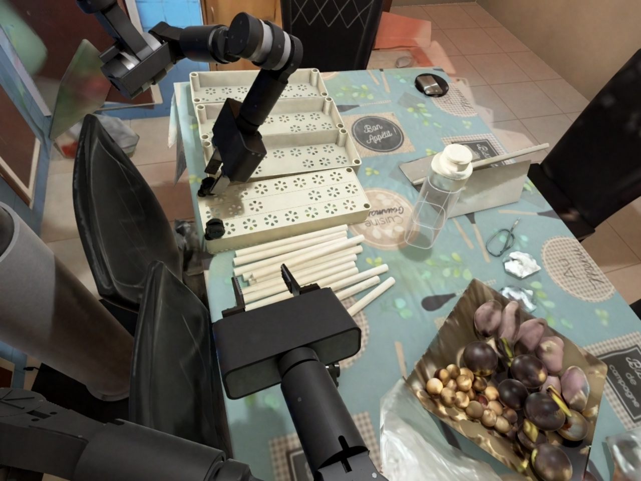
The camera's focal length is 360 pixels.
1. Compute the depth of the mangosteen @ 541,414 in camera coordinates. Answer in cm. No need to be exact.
58 cm
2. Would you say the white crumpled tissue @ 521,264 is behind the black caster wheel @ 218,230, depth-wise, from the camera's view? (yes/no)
yes
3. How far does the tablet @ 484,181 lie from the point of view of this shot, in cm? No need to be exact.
84 cm
